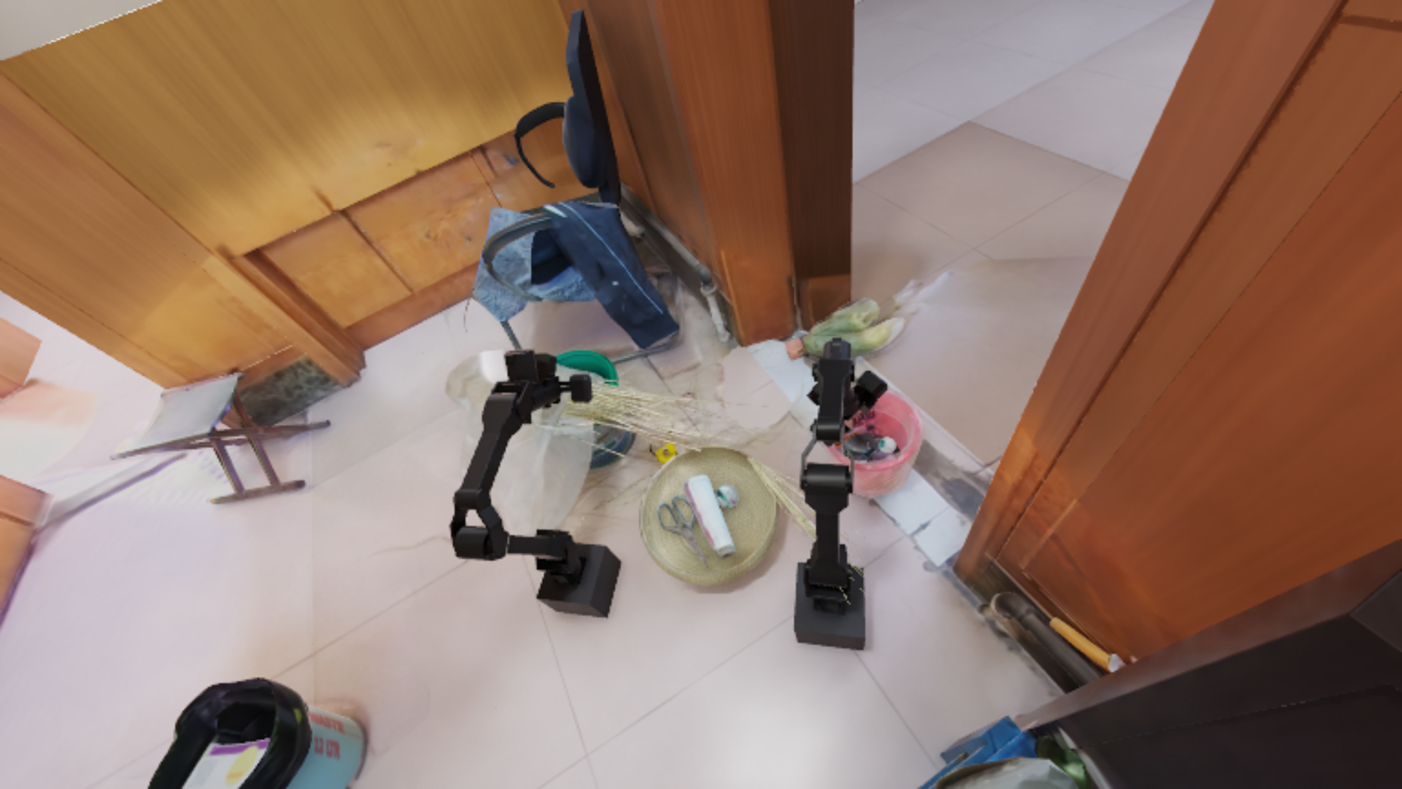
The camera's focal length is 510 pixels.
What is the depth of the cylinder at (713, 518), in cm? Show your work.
Physical size ≈ 22.1 cm
Endpoints: (692, 476), (731, 555)
Size in the image = sqrt((731 - 692)^2 + (555 - 476)^2) = 88 px
Distance = focal length * physical size / size in the image = 510 * 22.1 / 88 = 128.1 cm
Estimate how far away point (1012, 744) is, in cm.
64.8
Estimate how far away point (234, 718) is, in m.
1.106
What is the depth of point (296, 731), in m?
1.009
